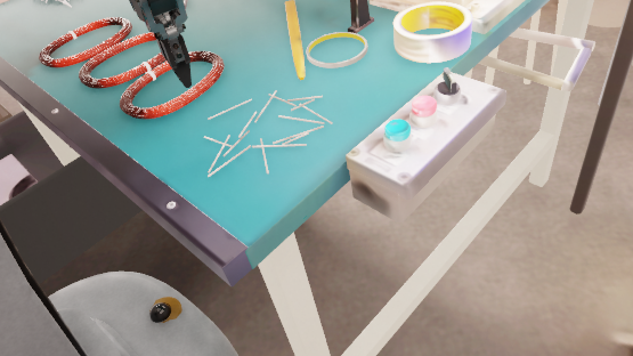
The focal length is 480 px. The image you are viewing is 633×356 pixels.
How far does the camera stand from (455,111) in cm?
48.4

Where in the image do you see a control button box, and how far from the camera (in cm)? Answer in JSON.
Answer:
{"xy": [429, 162], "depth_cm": 43.8}

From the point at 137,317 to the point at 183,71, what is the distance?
23.93 inches

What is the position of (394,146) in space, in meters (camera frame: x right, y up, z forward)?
(0.074, 0.030, 0.451)

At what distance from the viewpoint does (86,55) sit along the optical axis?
725 mm

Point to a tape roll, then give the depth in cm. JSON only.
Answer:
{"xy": [415, 21], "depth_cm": 63.3}

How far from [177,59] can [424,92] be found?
10.23 inches

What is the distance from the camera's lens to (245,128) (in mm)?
543

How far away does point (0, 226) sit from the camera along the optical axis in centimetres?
56.7

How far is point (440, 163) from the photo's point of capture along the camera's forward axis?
1.469 ft

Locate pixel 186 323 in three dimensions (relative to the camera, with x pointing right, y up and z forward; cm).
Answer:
(-24.4, -27.4, 91.1)

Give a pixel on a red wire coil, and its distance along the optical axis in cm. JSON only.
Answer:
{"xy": [45, 55], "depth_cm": 74.3}

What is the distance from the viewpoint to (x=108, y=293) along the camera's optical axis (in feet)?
3.233

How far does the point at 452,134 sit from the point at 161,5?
0.959 ft

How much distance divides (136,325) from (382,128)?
2.233 ft

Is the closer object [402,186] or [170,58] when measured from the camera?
[402,186]

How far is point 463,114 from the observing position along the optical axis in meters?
0.479

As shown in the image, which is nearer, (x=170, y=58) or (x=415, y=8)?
(x=170, y=58)

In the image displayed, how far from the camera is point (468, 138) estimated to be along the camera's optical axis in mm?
471

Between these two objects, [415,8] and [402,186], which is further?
[415,8]
